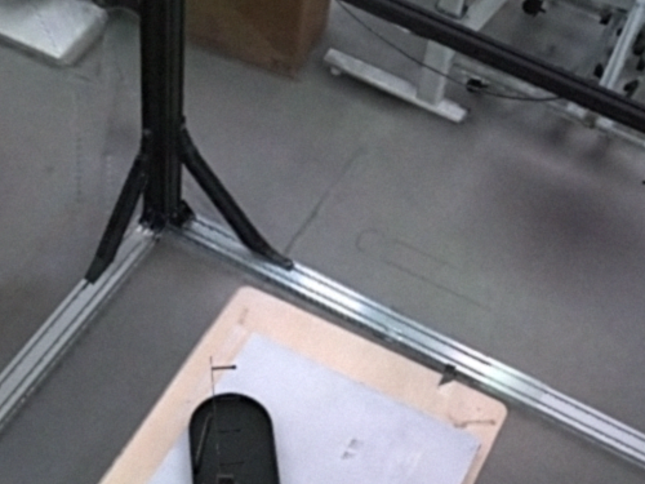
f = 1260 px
Looking through the camera, the point at (x=283, y=342) is about 2.52 metres away.
The point at (x=308, y=355) sits 2.51 metres from the camera.
The camera sees the point at (x=277, y=319) at a depth of 2.56 metres.
The camera is separated from the point at (x=270, y=444) by 2.34 metres.
